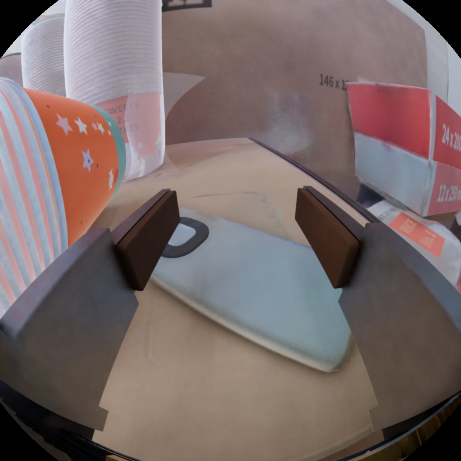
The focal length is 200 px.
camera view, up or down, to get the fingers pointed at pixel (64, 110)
up

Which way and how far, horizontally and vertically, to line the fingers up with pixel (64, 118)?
4.1 inches left, 2.2 inches up

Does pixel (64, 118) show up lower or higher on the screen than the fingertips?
higher

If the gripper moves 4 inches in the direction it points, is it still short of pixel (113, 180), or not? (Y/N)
N

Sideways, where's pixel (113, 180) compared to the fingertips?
4.5 inches left

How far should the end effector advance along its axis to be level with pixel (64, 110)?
roughly 0.9 inches

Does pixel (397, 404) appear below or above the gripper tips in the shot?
below

